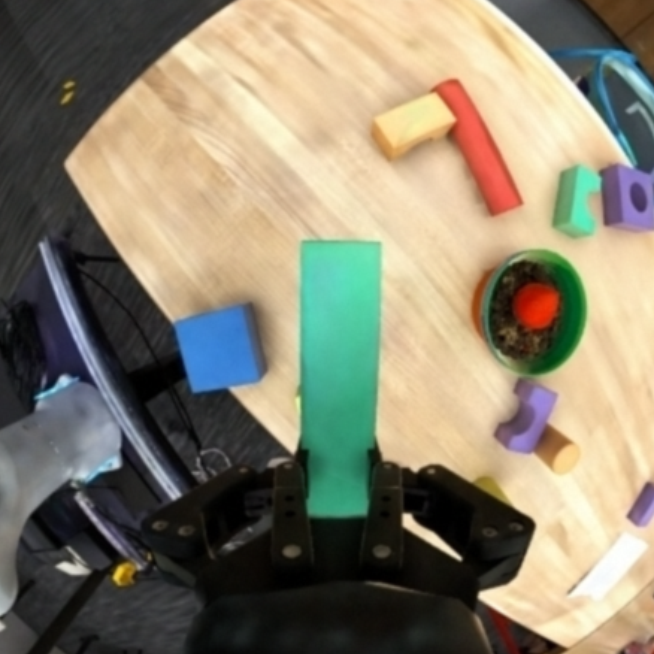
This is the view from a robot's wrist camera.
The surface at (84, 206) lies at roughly 130.2 cm from the camera.
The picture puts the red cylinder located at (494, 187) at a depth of 28.1 cm.
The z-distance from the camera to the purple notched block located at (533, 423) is 30.8 cm.
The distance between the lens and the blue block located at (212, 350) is 31.1 cm.
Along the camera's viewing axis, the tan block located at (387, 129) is 27.4 cm out.
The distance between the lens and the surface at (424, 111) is 26.9 cm.
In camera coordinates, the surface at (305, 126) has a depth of 31.3 cm.
